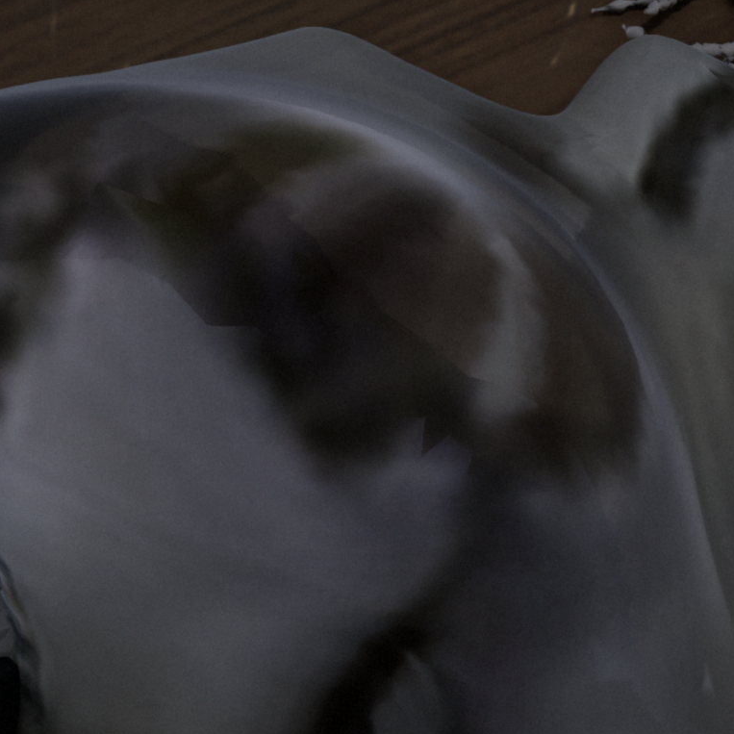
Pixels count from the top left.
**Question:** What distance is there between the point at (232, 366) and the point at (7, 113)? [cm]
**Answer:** 4.3

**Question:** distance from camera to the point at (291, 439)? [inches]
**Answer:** 1.8

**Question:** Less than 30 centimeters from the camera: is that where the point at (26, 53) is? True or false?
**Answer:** true

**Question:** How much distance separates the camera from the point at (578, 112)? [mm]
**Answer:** 135

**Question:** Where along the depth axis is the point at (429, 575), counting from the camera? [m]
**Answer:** 0.049

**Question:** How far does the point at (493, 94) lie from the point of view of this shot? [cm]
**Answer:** 17.7

